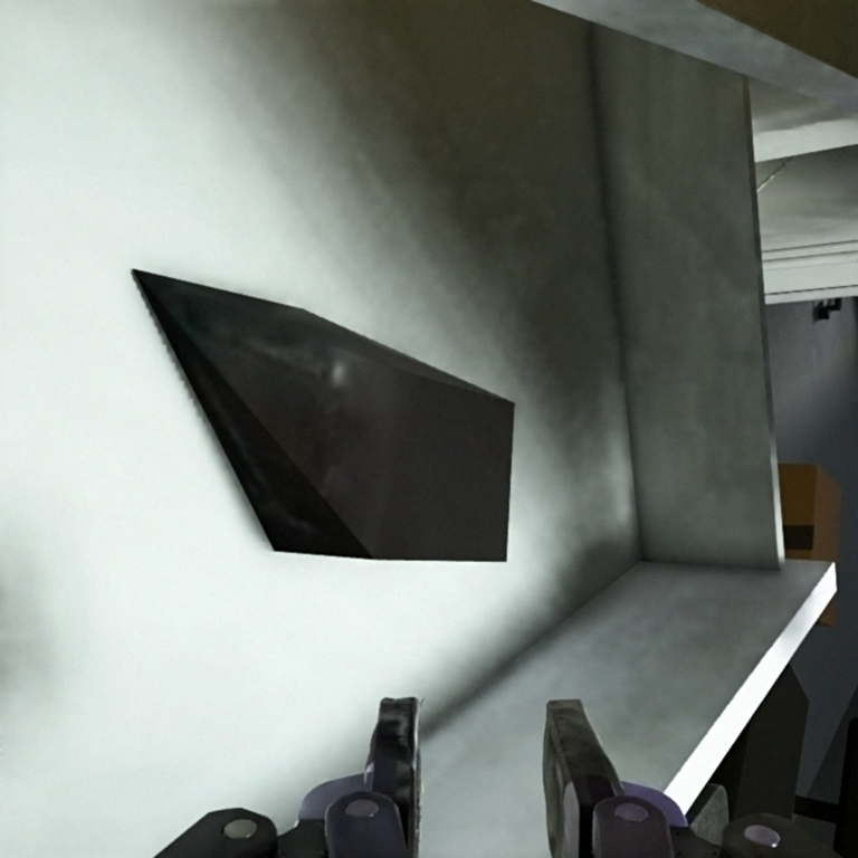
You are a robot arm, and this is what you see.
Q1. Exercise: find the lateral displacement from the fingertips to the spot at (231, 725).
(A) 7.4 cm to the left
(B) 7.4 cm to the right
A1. (A)

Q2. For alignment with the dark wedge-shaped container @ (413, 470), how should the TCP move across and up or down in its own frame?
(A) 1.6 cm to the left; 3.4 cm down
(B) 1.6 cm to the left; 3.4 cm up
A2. (B)

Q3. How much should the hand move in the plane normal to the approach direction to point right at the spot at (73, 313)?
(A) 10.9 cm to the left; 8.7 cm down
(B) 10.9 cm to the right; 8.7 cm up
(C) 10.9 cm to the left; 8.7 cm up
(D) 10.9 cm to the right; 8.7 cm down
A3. (C)

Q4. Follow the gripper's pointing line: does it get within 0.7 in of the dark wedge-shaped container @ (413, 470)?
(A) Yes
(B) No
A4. (B)

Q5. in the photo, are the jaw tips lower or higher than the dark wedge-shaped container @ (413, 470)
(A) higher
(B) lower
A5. (B)

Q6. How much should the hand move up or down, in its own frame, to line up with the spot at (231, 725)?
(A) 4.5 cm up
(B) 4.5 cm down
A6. (B)

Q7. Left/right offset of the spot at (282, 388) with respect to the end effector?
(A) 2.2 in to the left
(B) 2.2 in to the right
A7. (A)

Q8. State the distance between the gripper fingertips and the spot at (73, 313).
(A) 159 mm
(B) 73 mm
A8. (A)

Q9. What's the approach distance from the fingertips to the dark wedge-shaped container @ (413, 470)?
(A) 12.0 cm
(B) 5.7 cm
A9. (A)

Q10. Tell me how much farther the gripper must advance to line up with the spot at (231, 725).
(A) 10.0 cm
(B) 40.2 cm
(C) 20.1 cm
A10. (A)

